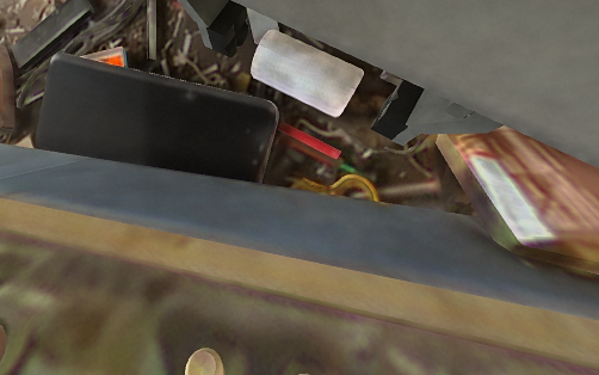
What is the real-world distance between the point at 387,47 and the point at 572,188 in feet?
0.325

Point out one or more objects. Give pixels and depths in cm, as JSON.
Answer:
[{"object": "dark grey bar", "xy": [39, 37], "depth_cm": 14.8}, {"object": "white cylinder", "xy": [286, 62], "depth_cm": 13.5}]

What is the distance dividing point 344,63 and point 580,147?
0.317 feet

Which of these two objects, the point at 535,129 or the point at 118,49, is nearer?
the point at 535,129

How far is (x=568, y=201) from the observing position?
118 millimetres

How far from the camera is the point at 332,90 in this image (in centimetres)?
13.9

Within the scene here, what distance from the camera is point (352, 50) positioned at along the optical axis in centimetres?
7.2

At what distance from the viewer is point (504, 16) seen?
5.1 centimetres

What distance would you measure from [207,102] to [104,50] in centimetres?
8.7

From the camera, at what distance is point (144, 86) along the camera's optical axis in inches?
5.95

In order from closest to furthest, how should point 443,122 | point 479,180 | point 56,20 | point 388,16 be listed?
1. point 388,16
2. point 443,122
3. point 479,180
4. point 56,20

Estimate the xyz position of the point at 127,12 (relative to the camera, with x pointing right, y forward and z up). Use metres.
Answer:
(-0.120, 0.151, 0.121)

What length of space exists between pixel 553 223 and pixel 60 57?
0.270m

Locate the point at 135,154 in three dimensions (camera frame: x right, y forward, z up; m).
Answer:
(-0.112, 0.156, 0.024)

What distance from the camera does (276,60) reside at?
5.32 inches

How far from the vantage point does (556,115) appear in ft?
0.214

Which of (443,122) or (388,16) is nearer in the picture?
(388,16)

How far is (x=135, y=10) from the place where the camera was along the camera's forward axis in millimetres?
153
